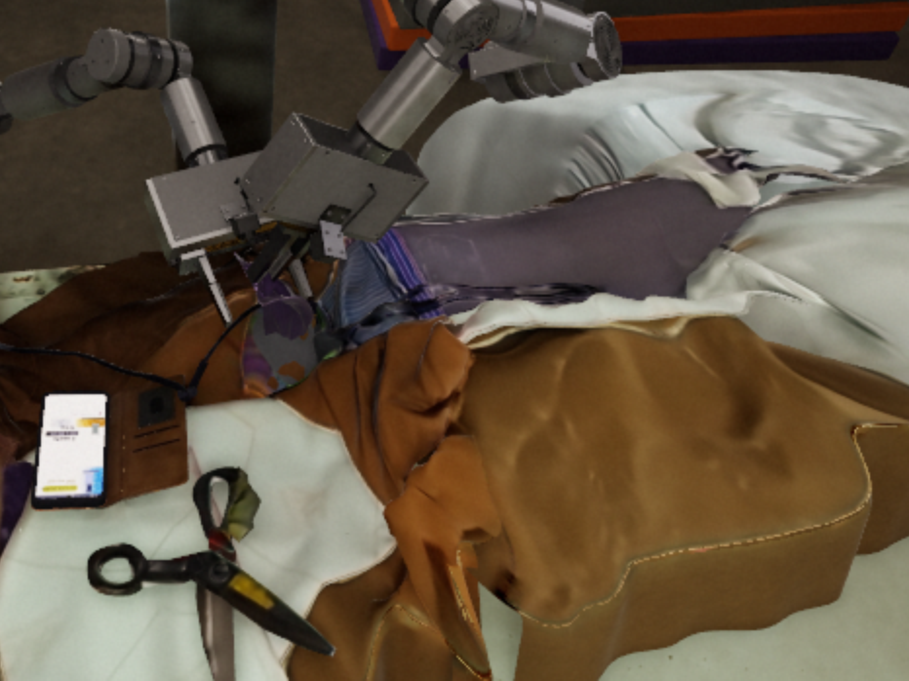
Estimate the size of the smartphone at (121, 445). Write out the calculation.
Real size ≈ 16.8 cm
Opposite edges: (35, 449), (187, 443)
Size in the image = √((187 - 35)² + (449 - 443)²) = 152 px
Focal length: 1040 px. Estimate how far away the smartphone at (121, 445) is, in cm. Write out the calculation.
Distance from the camera = focal length · real size / size in the image = 1040 · 16.8 / 152 = 114.9 cm
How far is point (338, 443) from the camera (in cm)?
119.1
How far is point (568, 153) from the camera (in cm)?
168.8
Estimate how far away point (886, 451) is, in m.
1.11
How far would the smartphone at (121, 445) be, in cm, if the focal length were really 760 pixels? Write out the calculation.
Distance from the camera = focal length · real size / size in the image = 760 · 16.8 / 152 = 84.0 cm
